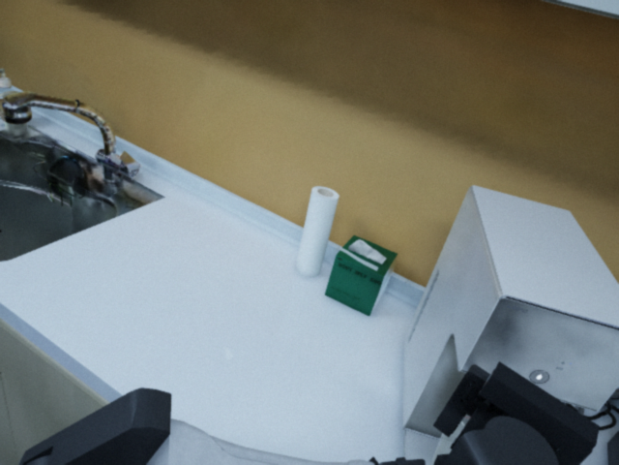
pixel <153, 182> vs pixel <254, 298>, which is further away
It's pixel <153, 182>.
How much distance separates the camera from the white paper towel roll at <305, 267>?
1111 mm.
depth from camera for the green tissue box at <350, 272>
That's 1023 mm.
